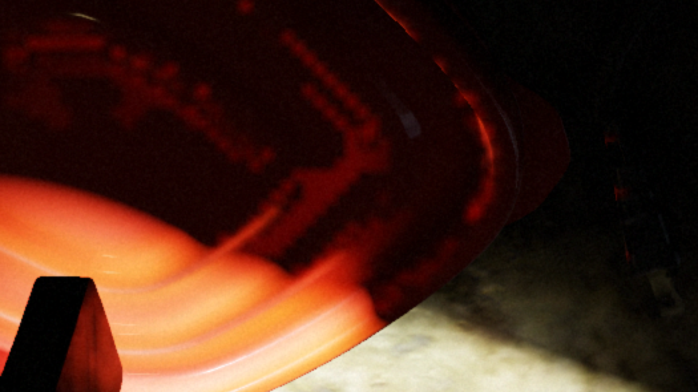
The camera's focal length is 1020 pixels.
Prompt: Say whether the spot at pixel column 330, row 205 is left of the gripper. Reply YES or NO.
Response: YES

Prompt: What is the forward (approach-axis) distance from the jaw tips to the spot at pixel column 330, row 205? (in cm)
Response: 6.5 cm or so.

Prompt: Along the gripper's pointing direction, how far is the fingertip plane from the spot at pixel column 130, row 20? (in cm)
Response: It's 5.9 cm.

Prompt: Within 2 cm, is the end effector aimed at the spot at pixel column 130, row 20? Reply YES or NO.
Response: NO

